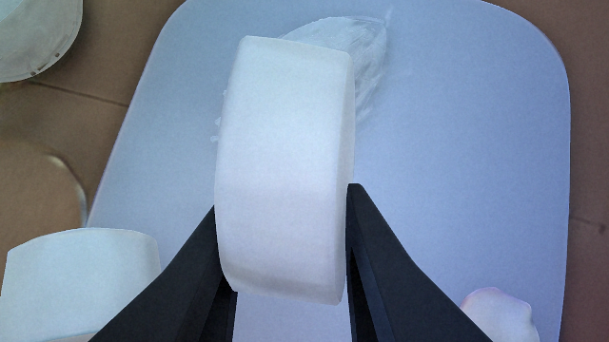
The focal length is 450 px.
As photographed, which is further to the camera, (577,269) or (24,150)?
(24,150)

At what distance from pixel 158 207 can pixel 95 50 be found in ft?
0.339

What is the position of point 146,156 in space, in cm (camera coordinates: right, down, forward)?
(-7.8, -0.7, 22.3)

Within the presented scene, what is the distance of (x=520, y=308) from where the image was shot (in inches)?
7.26

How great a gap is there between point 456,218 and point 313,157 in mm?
135

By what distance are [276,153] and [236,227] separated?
0.015 m

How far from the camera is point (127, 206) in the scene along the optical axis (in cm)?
21.6

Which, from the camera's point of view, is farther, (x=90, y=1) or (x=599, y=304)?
(x=90, y=1)

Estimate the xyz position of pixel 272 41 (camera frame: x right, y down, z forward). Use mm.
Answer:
(-7, -30, 103)

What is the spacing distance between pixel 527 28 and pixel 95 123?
0.225 meters

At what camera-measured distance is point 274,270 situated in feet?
0.283

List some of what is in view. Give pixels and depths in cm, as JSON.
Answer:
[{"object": "thick white radish chunk", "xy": [282, 161], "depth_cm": 8.3}]

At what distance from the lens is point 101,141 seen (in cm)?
23.5

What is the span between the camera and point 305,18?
23.8 centimetres

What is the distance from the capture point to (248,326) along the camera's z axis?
0.194 meters

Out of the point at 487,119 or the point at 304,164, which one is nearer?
the point at 304,164

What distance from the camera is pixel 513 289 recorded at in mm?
188

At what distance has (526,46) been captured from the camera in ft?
0.725
